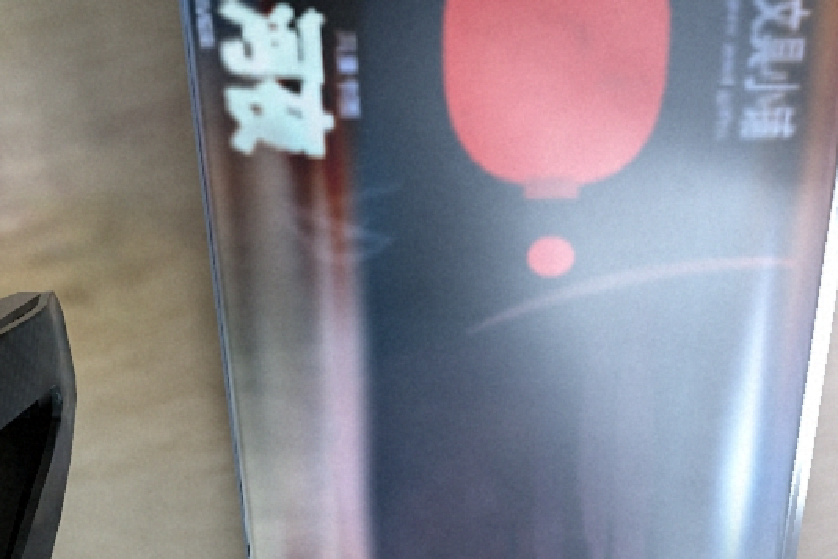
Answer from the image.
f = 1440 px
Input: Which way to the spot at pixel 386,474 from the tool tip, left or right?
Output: Measured against the claw, the spot at pixel 386,474 lies left.
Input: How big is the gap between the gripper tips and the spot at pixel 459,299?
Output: The spot at pixel 459,299 is located 2.0 cm from the end effector's fingertips.
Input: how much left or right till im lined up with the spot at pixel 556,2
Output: To be in line with the spot at pixel 556,2, the fingertips should slide 0.5 cm right.
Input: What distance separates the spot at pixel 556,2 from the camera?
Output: The camera is separated from the spot at pixel 556,2 by 15.7 cm.
